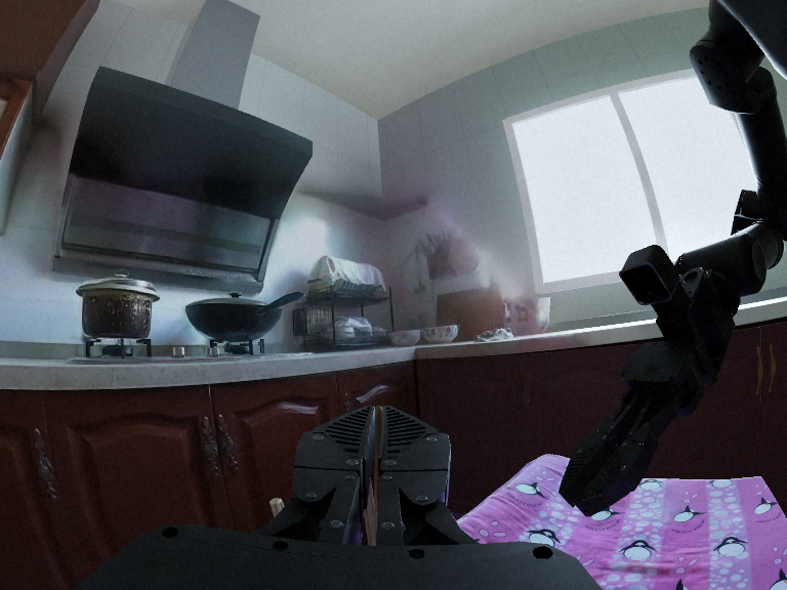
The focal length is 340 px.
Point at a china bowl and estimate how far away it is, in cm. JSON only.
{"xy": [443, 337], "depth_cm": 154.8}
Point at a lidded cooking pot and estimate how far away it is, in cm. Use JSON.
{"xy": [118, 301], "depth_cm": 68.4}
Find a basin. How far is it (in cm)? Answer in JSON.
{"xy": [534, 313], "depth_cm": 141.8}
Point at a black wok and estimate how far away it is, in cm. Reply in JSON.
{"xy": [217, 326], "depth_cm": 95.8}
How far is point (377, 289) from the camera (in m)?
1.85
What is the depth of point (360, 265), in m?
1.80
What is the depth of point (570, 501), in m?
0.24
